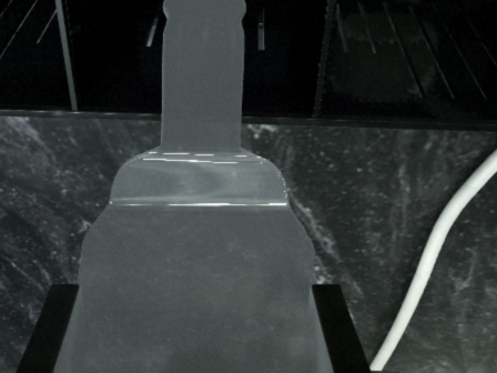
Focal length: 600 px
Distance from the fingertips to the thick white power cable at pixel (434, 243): 0.246 metres.
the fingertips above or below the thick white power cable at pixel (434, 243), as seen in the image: Below.
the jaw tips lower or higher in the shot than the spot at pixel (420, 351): Higher.
